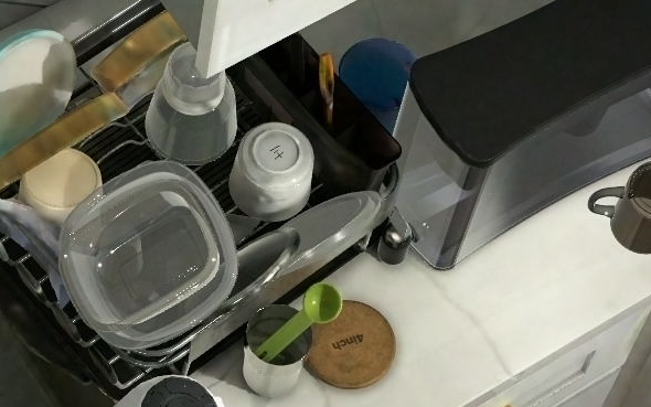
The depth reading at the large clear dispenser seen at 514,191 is 9.0 feet.
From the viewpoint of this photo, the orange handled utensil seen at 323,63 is 8.8 feet away.
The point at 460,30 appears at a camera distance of 9.7 feet.
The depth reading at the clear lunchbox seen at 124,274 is 8.6 feet.
